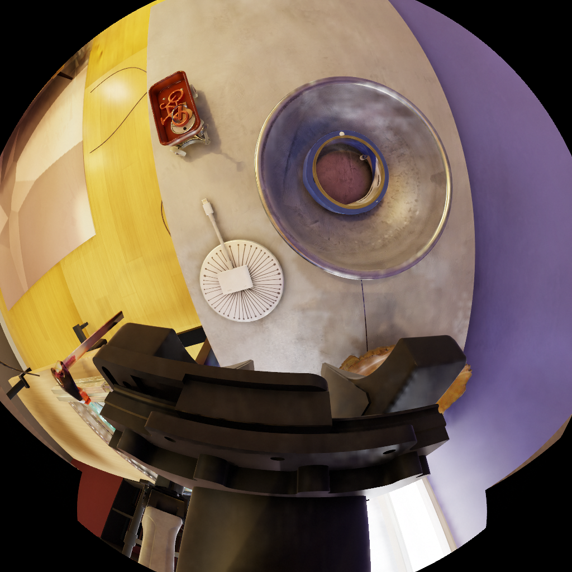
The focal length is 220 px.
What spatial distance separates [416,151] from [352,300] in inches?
8.03

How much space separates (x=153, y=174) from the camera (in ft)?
2.841

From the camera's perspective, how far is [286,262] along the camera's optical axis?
25.7 centimetres

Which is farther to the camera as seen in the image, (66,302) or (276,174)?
(66,302)

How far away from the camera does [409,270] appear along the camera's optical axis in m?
0.265

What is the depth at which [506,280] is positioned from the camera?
8.33 inches

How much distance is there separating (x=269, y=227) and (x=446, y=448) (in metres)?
0.770

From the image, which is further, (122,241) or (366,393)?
(122,241)

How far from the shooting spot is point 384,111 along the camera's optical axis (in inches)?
6.33

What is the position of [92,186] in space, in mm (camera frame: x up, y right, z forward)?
(601, -1172, 837)

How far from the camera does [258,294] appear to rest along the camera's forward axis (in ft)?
0.852

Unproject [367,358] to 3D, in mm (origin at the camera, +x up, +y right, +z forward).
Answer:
(-93, 104, 252)

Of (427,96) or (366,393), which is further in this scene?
(427,96)

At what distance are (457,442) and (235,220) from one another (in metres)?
0.735

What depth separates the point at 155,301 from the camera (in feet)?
3.505

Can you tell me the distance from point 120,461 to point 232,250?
0.854 m

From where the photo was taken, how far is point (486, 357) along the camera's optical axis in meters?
0.273
